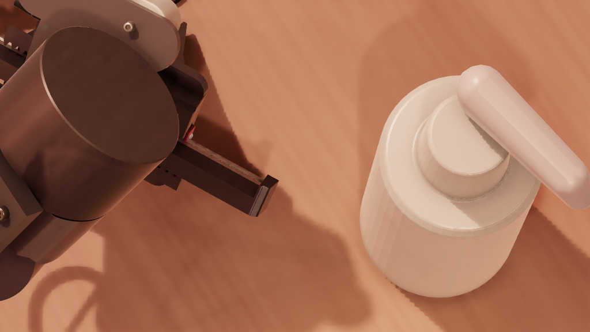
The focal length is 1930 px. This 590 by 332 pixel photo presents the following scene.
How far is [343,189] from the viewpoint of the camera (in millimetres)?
891

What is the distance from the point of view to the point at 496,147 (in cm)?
71.3

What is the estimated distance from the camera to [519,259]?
883mm

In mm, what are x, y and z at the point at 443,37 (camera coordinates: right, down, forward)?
(70, -60, 906)

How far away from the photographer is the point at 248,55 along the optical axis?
0.904m

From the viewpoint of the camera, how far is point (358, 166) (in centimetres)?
89.3

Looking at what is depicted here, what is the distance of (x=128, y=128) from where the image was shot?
2.293ft

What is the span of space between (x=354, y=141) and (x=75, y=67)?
0.225 metres

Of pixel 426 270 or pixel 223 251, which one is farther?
pixel 223 251

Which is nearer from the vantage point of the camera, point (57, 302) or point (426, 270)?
point (426, 270)

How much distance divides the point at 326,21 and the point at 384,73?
0.037 meters

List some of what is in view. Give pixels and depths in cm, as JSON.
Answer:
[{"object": "pale pump bottle", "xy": [412, 254], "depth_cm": 80.0}]

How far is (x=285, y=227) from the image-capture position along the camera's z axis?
887 mm

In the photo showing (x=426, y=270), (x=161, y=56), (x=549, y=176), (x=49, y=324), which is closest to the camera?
(x=549, y=176)

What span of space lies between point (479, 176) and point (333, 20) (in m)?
0.213

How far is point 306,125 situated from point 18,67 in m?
0.145

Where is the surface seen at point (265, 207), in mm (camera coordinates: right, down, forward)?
(-13, 18, 824)

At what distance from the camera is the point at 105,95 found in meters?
0.701
